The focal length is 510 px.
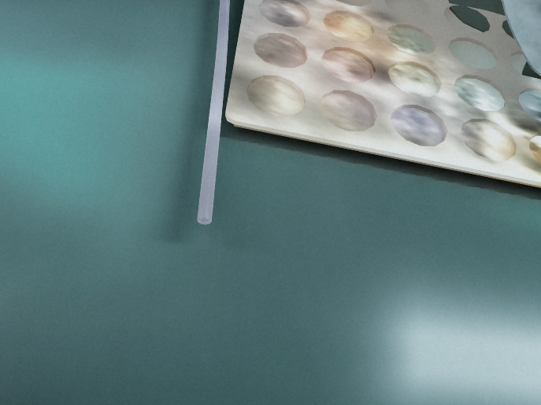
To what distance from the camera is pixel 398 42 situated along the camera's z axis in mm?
215

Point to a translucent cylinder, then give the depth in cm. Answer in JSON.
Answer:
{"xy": [209, 171], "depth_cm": 15.0}

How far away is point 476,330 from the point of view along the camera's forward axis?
14.2cm

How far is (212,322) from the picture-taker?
0.435ft

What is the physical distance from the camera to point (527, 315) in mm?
148

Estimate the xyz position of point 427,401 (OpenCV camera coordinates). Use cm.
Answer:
(4.0, 5.1, 12.8)

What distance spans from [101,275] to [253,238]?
0.142 ft

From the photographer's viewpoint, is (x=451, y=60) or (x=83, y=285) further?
(x=451, y=60)

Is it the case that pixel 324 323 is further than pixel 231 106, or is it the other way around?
pixel 231 106

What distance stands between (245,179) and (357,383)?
70 millimetres

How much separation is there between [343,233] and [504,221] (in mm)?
58

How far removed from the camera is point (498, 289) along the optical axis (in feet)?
0.50

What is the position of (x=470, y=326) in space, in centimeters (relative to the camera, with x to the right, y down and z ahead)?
(5.7, 3.5, 14.3)

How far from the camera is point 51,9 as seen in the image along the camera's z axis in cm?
20.0

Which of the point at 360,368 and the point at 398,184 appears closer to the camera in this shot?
the point at 360,368

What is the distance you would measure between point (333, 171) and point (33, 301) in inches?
3.84

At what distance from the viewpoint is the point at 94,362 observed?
12.2 cm

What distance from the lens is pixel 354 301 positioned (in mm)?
142
